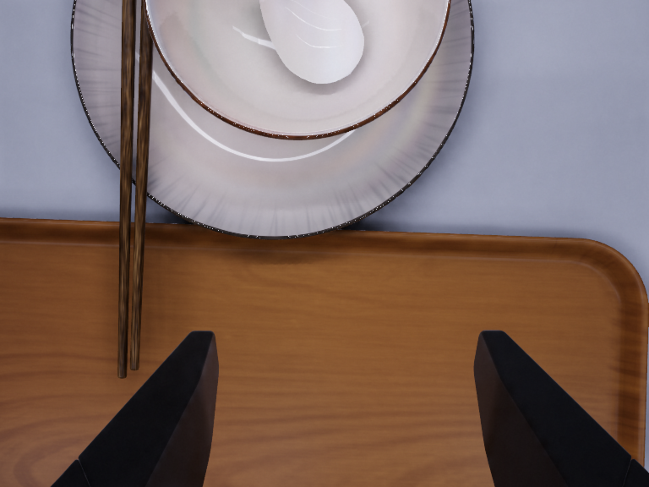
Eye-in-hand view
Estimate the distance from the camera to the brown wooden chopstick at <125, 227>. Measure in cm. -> 28.1 cm
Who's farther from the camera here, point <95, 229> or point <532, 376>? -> point <95, 229>
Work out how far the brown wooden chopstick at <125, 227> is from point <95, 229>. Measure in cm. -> 3.2 cm
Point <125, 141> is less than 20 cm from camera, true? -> no
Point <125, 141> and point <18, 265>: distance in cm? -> 8.8 cm
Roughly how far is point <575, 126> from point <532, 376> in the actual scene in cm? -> 24.8 cm
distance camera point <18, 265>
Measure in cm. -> 31.3 cm
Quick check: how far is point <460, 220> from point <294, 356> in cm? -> 10.5 cm
